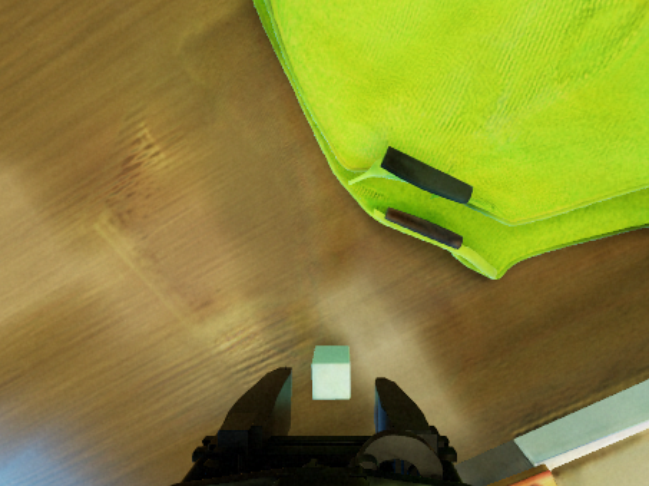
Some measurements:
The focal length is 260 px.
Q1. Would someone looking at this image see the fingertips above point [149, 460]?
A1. Yes.

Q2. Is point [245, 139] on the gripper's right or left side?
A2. From what I can see, left.

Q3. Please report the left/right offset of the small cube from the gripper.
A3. 0.002 meters to the right, roughly.

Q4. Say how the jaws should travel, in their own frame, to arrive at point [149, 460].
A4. It needs 0.136 meters to the left, 0.070 meters down and 0.051 meters forward.

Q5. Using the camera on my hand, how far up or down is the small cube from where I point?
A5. 0.009 meters up relative to the gripper axis.

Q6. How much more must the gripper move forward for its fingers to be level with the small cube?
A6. 0.012 meters more.

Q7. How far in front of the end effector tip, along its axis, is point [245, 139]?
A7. 0.012 meters.

